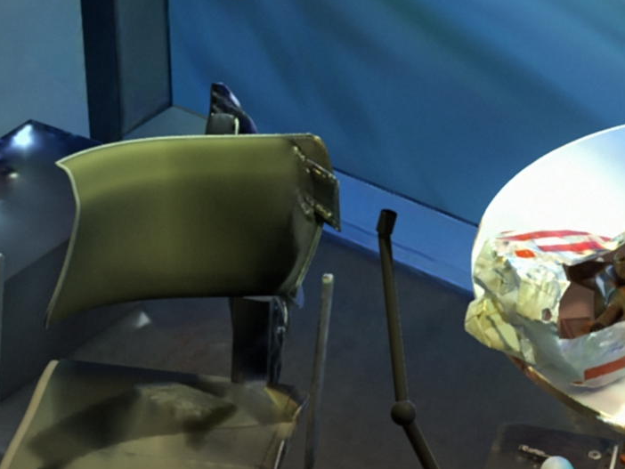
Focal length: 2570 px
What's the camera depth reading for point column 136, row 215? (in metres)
3.91
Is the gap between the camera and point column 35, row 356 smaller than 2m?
no
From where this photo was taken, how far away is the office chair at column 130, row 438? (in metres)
4.09
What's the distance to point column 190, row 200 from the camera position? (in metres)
3.92
